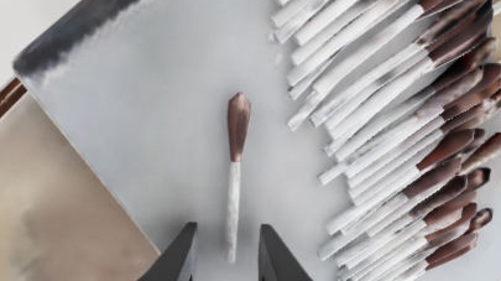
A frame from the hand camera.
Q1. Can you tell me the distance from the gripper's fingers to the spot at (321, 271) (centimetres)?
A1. Approximately 4.3cm

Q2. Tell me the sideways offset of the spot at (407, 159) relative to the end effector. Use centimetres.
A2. Right: 5.8cm

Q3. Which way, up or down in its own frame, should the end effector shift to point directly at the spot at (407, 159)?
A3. Up

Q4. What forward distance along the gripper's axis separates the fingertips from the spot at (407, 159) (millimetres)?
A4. Approximately 17mm

